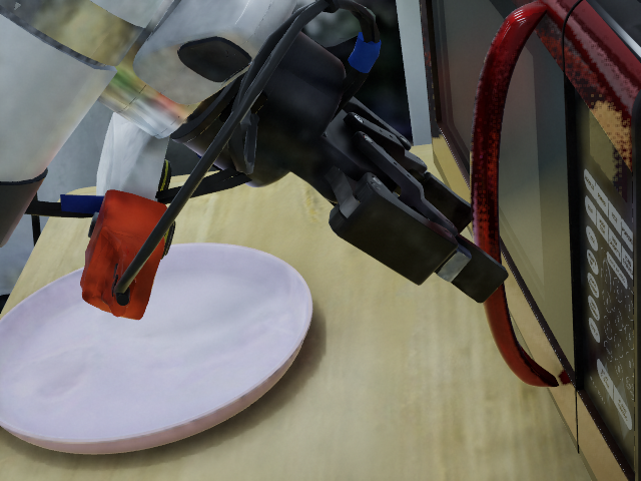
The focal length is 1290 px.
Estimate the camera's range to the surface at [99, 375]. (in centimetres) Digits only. 91.1
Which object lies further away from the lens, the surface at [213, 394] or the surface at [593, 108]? surface at [213, 394]
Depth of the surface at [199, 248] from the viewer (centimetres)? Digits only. 101.4
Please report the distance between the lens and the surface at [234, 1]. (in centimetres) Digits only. 52.3
